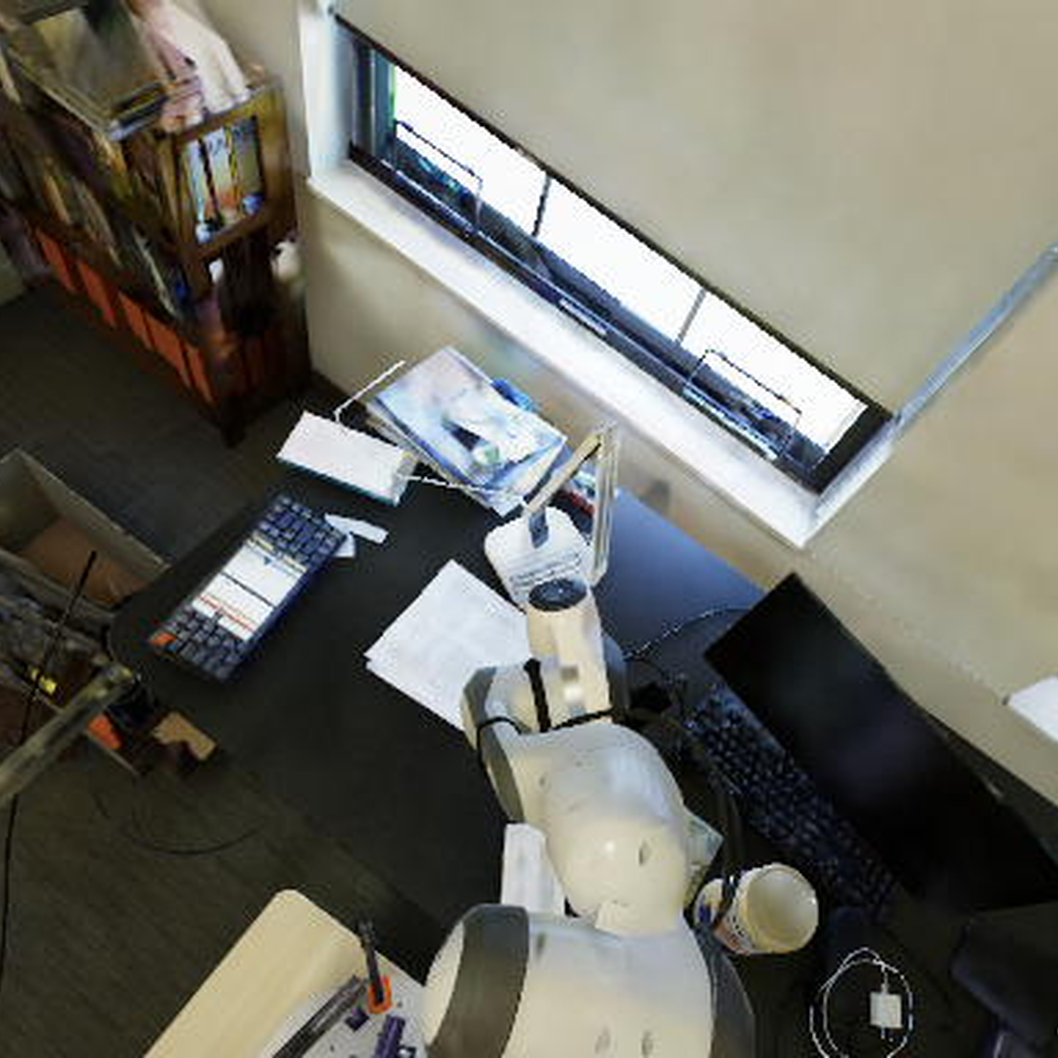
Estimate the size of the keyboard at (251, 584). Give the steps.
Actual size ≈ 30.6 cm
Opposite edges: (184, 668), (311, 512)
Apparent size = √((311 − 184)² + (668 − 512)²) = 201 px
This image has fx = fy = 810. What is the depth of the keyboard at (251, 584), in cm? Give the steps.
Distance = focal length × actual size / apparent size = 810 × 30.6 / 201 = 123.3 cm
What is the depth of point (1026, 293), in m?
1.068
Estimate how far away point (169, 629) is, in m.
1.195
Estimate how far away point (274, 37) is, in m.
1.494
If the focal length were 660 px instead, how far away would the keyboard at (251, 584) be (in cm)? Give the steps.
Distance = focal length × actual size / apparent size = 660 × 30.6 / 201 = 100.5 cm
